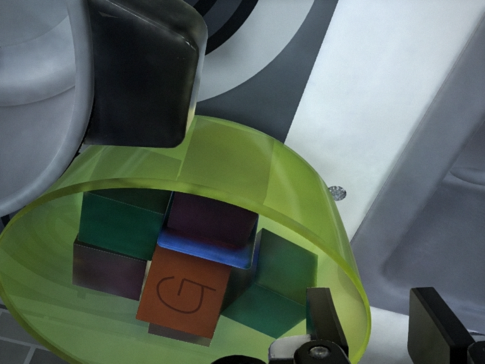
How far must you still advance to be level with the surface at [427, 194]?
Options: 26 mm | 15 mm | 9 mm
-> 26 mm
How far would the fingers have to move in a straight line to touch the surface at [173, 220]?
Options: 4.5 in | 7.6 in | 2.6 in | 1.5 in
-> 2.6 in
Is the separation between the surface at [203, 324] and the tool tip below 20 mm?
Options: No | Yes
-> No
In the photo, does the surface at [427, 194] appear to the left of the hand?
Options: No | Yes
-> No
